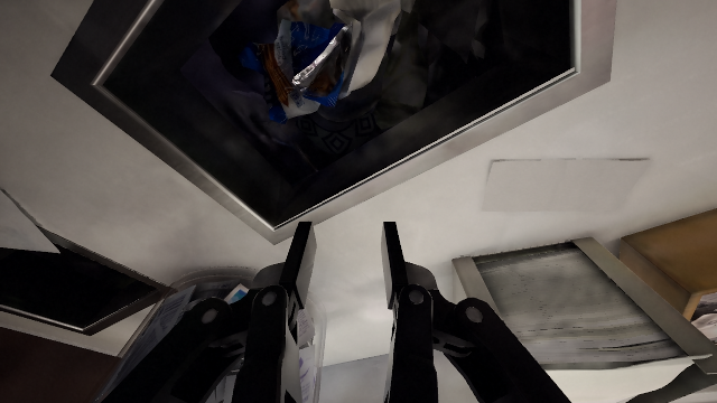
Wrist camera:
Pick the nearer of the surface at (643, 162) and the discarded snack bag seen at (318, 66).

surface at (643, 162)

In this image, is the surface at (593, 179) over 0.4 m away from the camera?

No

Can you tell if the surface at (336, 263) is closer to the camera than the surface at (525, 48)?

No

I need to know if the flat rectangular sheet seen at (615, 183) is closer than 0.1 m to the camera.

No

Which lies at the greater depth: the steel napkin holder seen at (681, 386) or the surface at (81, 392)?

surface at (81, 392)

